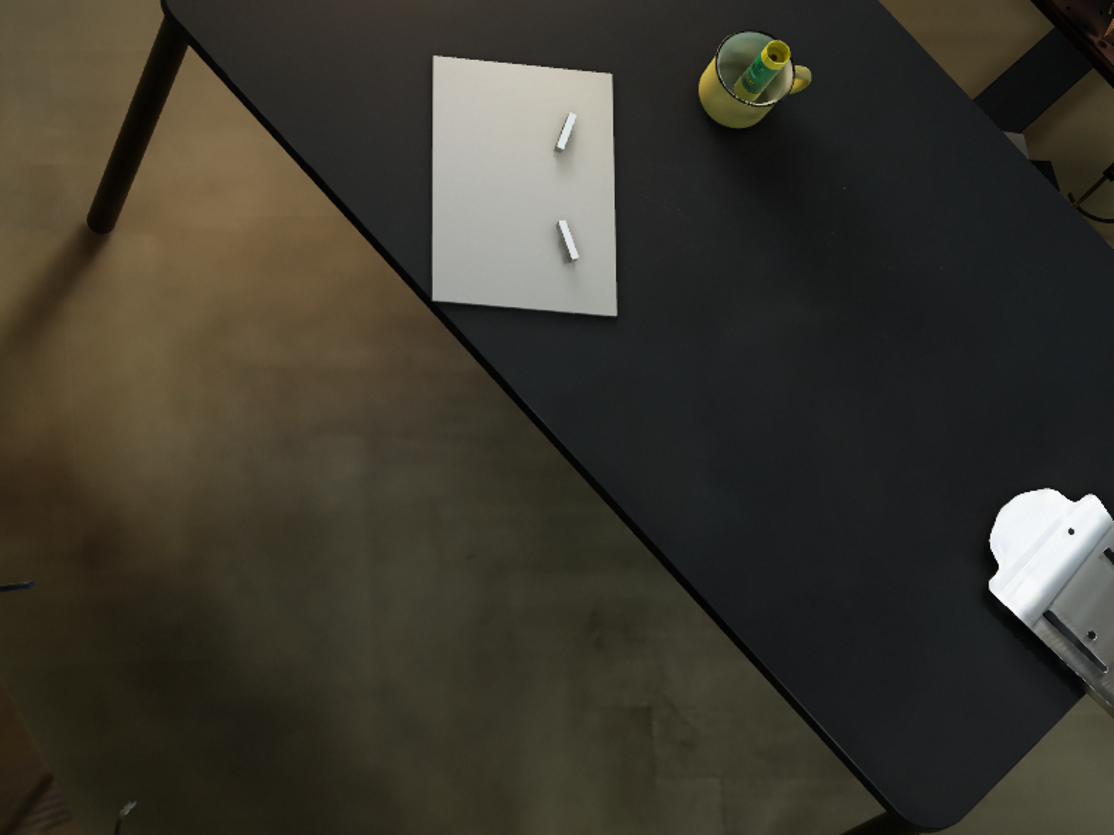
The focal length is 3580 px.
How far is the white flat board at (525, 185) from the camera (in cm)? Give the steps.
True size ≈ 21.4 cm
Opposite edges: (432, 185), (614, 186)
Size in pixels = √((614 − 432)² + (186 − 185)²) = 182 px
Distance = focal length × true size / size in pixels = 3580 × 21.4 / 182 = 420.9 cm
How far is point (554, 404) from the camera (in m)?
3.982
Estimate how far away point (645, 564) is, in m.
4.732
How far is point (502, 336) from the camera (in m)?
3.997
